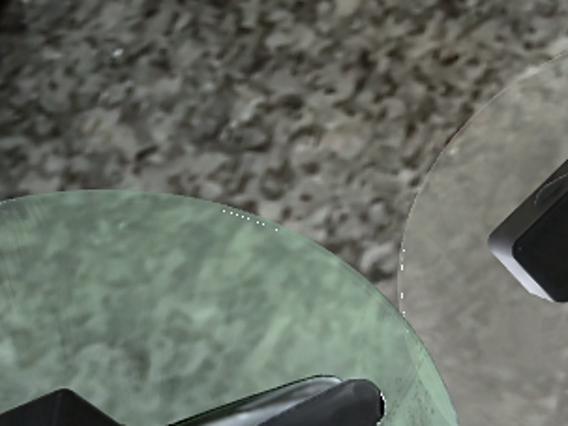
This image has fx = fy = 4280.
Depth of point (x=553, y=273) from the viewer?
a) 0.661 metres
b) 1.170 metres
b
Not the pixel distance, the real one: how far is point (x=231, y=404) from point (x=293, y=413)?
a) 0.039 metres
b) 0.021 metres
b
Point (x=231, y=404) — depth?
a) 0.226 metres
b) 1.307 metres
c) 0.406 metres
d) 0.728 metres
b
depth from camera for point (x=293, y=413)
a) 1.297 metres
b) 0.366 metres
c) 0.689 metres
a
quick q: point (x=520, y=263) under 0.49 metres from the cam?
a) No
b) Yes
a
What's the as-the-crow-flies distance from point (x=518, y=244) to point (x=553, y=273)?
0.012 metres
